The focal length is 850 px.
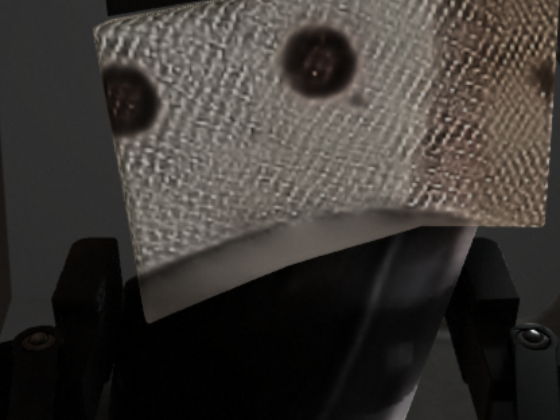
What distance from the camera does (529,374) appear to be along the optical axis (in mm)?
125

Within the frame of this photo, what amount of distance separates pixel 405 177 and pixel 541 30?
3.0 cm

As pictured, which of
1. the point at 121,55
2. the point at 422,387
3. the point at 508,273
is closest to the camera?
the point at 121,55

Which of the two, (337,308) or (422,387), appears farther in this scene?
(422,387)

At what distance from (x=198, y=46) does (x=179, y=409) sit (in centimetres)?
5.9

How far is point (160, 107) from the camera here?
5.02 inches

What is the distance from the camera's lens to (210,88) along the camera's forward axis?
12.7cm

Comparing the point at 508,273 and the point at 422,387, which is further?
the point at 422,387

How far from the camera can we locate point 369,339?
0.456ft

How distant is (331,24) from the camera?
4.93 inches

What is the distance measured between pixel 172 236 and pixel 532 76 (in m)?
0.061

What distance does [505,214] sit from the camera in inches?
5.31

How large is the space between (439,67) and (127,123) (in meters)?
0.048

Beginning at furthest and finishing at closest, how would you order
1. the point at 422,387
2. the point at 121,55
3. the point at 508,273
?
the point at 422,387
the point at 508,273
the point at 121,55

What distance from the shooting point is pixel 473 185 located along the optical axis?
13.3 cm

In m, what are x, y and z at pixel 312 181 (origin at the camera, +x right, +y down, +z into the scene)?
(0.005, -0.005, 0.132)

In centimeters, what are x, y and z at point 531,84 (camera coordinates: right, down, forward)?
(3.8, -1.9, 12.9)

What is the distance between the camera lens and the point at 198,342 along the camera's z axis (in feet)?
0.449

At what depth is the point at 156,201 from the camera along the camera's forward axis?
0.131 metres

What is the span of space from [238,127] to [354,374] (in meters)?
0.045

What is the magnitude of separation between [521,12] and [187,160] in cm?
5.5

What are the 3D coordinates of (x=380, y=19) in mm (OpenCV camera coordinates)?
(15, -28, 125)
